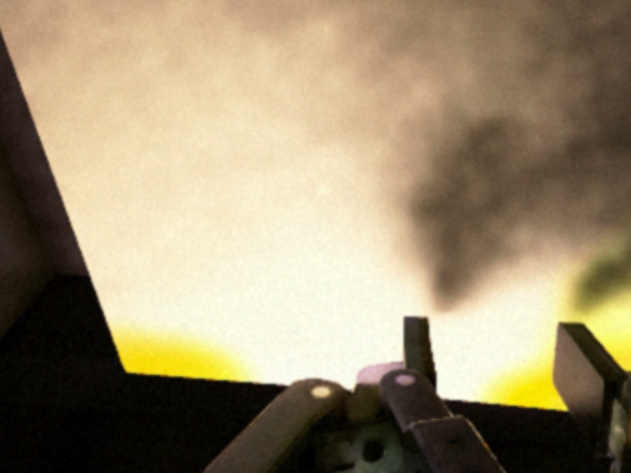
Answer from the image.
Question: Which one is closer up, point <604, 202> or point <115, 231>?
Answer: Point <604, 202>

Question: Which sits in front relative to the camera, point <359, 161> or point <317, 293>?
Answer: Point <359, 161>

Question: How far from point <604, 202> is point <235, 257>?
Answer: Around 11.9 centimeters

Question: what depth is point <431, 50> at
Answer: Around 13.4 centimeters

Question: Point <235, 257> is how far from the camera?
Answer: Around 18.6 centimeters

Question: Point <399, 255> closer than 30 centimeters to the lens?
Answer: Yes

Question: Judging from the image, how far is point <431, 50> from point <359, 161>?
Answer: Around 3.8 centimeters

